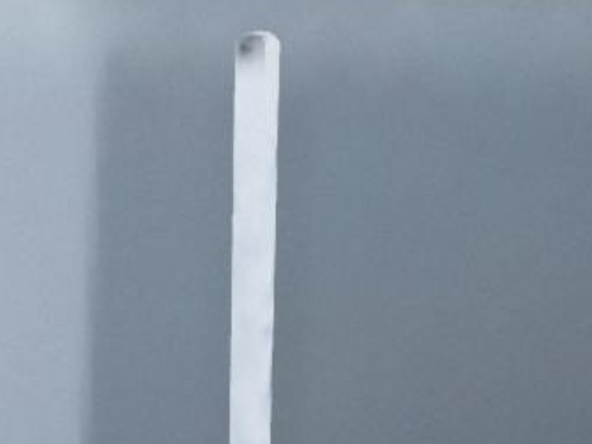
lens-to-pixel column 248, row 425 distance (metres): 0.11
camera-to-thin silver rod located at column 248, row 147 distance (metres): 0.10
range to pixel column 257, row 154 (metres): 0.10
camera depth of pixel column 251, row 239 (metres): 0.11
